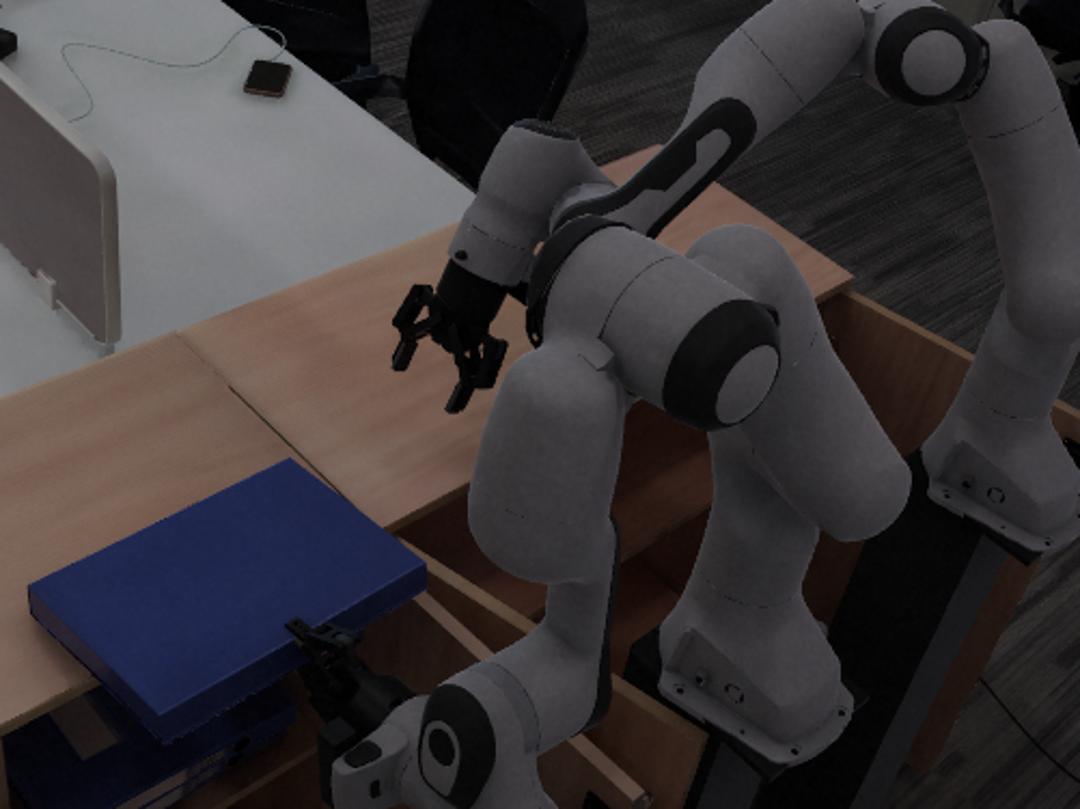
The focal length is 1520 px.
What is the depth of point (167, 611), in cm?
148.5
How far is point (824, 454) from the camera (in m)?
1.346
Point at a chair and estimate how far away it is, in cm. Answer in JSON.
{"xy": [518, 52], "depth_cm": 284.3}
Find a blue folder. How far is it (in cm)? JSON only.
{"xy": [242, 566], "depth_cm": 154.7}
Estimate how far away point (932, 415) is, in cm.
227.0
